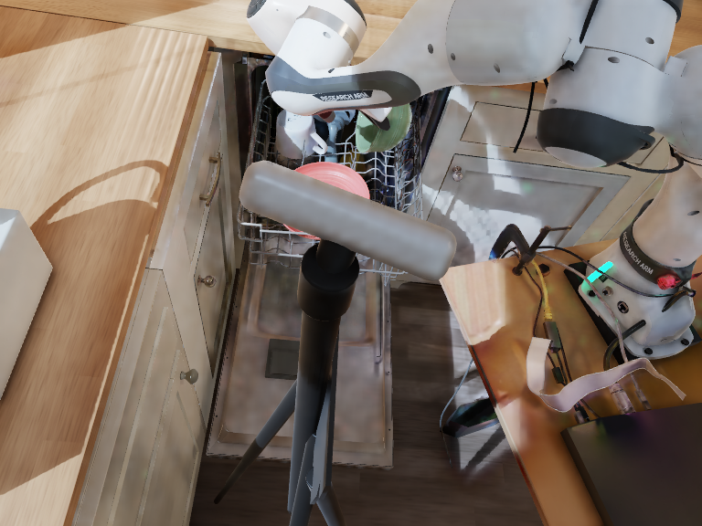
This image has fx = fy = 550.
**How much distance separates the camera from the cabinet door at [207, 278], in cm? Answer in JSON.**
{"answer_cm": 112.6}

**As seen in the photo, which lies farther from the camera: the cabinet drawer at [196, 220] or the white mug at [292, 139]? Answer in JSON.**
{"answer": "white mug"}

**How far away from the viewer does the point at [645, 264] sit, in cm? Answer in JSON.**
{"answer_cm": 91.2}

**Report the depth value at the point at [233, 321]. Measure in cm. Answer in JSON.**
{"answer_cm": 147.9}

